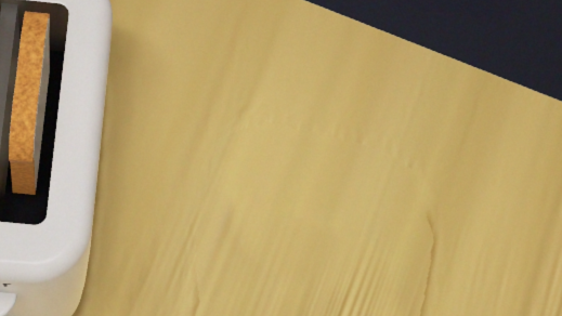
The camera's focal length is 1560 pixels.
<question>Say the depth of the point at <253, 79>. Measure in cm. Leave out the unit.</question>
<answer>114.1</answer>
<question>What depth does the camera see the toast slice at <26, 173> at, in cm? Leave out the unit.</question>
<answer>95.2</answer>
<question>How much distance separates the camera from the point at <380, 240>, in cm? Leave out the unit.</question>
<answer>111.2</answer>
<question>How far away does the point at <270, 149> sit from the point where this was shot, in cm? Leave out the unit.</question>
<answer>112.4</answer>
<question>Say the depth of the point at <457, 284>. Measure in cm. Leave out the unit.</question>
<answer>110.8</answer>
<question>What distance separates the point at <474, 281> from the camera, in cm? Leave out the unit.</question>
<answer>111.1</answer>
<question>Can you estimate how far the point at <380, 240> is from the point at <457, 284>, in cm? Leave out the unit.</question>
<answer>6.2</answer>
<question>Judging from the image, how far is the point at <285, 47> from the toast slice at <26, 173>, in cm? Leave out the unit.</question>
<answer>27.2</answer>
